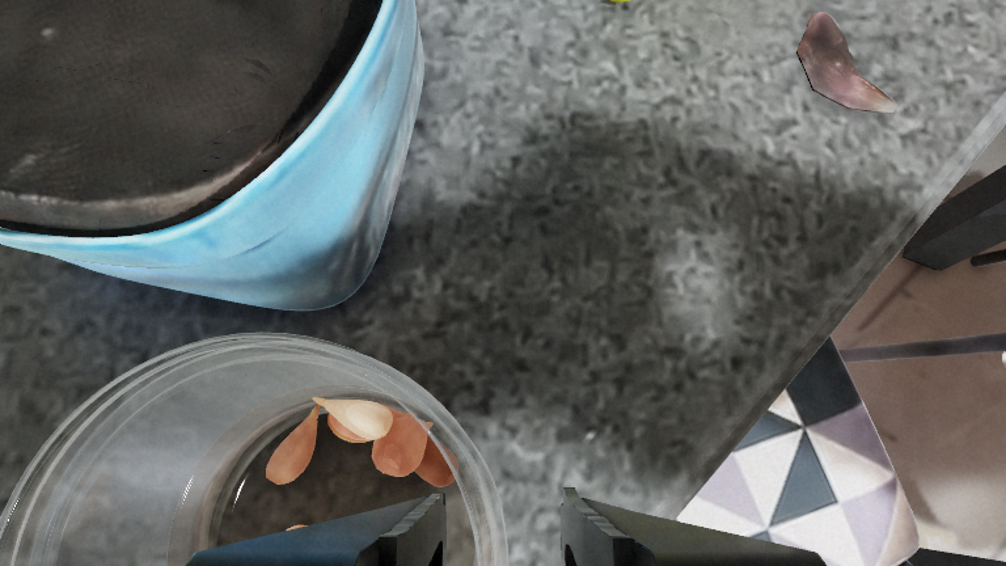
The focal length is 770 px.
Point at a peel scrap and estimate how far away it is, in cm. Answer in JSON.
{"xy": [837, 87], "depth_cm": 30.2}
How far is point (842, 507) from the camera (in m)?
0.571
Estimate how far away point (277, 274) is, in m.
0.230
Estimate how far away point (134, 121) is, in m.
0.224
